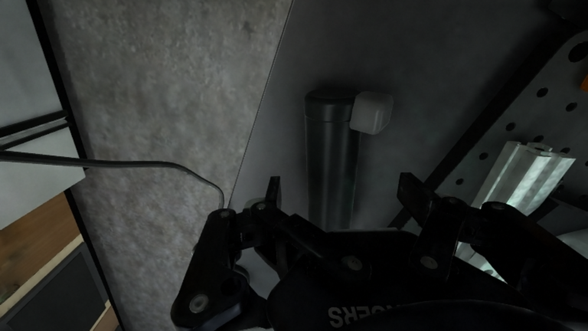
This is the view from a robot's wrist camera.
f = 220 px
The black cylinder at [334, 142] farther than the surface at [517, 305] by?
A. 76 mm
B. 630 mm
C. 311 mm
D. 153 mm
A. 76 mm
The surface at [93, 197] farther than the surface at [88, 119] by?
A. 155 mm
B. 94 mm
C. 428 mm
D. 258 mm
D. 258 mm
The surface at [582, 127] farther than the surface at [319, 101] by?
22 mm
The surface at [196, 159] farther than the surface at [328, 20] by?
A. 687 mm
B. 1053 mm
B. 1053 mm
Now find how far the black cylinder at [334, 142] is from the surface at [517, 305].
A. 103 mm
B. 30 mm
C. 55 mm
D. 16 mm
A. 103 mm
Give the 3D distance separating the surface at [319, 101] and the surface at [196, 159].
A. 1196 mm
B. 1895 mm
A. 1196 mm
